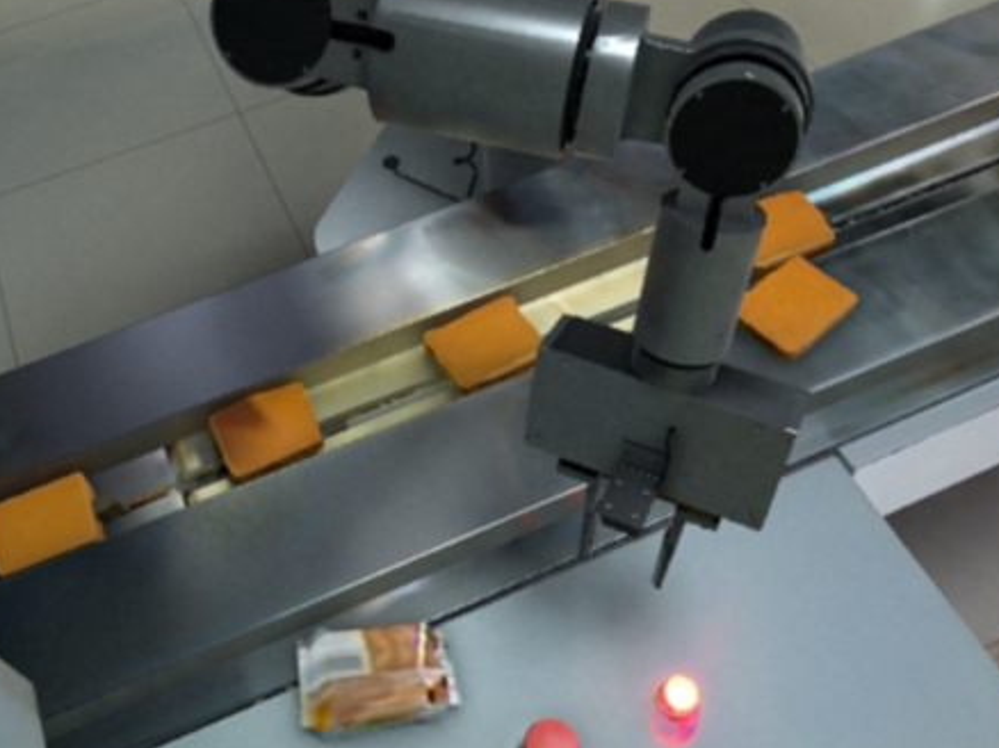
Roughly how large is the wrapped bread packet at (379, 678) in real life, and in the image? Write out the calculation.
Physical span: about 11.3 cm
Endpoints: (299, 683), (453, 674)
Apparent span = sqrt((453 - 299)^2 + (683 - 674)^2) = 154 px
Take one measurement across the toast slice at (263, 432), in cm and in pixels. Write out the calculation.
Physical span: about 8.5 cm
Endpoints: (221, 451), (314, 410)
Apparent span = sqrt((314 - 221)^2 + (451 - 410)^2) = 102 px
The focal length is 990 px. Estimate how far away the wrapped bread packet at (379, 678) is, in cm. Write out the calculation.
Distance = focal length * physical span / apparent span = 990 * 11.3 / 154 = 72.6 cm
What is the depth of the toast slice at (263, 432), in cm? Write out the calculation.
Distance = focal length * physical span / apparent span = 990 * 8.5 / 102 = 82.5 cm
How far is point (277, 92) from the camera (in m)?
2.322
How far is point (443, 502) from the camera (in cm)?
77.6
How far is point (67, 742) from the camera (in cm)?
73.4
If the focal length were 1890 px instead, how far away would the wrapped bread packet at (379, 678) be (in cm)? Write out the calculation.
Distance = focal length * physical span / apparent span = 1890 * 11.3 / 154 = 138.7 cm
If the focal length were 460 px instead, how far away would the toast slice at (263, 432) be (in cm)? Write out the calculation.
Distance = focal length * physical span / apparent span = 460 * 8.5 / 102 = 38.3 cm
